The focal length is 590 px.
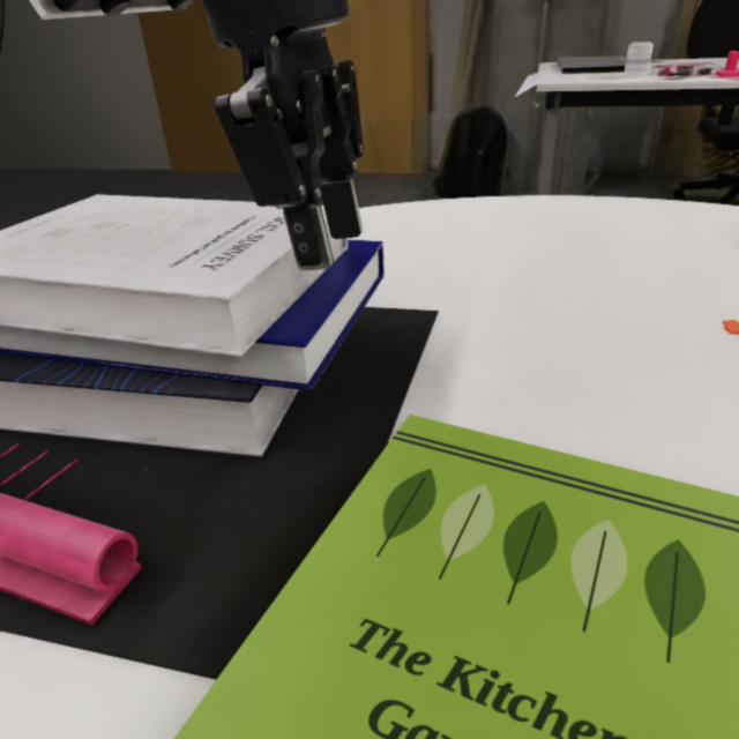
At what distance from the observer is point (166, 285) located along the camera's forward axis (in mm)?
331

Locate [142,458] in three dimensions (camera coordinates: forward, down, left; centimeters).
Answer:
(38.9, 5.9, 15.0)

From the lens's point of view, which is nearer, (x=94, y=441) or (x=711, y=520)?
(x=711, y=520)

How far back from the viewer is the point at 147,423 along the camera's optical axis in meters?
0.397

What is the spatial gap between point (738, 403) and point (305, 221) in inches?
12.78

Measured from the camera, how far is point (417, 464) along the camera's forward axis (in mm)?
308

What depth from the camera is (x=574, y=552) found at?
0.836 feet

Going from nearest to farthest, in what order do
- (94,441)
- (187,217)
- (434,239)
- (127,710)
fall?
(127,710)
(94,441)
(187,217)
(434,239)

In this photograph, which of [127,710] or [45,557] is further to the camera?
[45,557]

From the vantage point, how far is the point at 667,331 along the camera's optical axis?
505mm

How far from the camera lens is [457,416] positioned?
417 millimetres

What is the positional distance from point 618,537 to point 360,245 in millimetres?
309

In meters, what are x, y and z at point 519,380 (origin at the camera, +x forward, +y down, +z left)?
(0.452, 0.008, -0.115)

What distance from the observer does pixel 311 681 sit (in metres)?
0.212

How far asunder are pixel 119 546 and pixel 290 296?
18.4 cm

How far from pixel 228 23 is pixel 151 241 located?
0.158 meters

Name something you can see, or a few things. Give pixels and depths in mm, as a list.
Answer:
- dark blue book (43, 392): 402 mm

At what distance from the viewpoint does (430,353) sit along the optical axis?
0.492 metres
